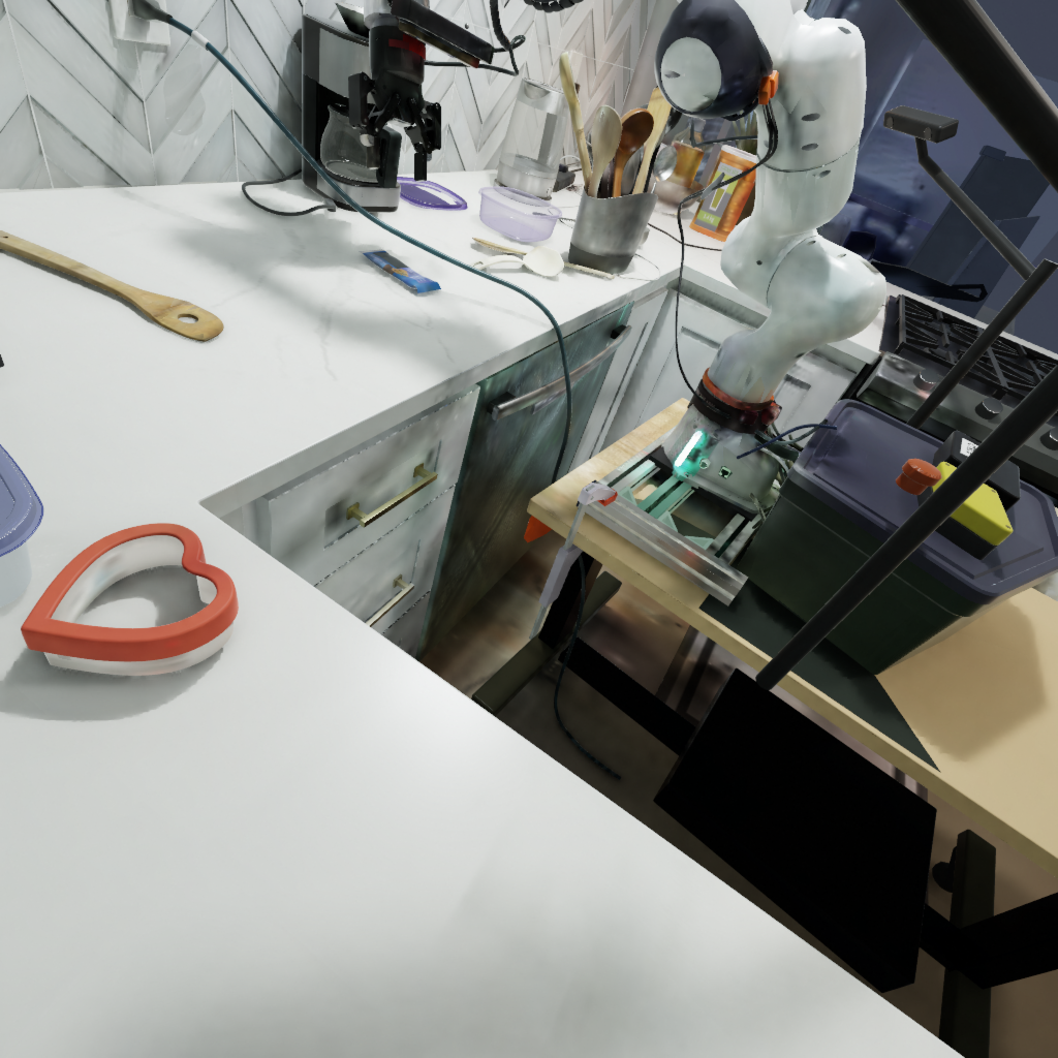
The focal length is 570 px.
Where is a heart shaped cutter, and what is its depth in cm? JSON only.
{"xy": [64, 646], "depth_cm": 31.9}
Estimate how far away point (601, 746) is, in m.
1.43
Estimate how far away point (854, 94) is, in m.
0.59
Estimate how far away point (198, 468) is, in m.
0.49
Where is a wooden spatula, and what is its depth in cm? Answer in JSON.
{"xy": [158, 307], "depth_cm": 63.6}
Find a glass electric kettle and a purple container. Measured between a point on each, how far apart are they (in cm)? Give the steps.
Glass electric kettle: at (535, 163), depth ≈ 138.4 cm
Purple container: at (515, 207), depth ≈ 129.4 cm
Difference in the image plane ≈ 16.4 cm
Depth difference = 138.4 - 129.4 = 9.0 cm
Total distance = √(difference in the image plane² + depth difference²) = √(16.4² + 9.0²) = 18.7 cm
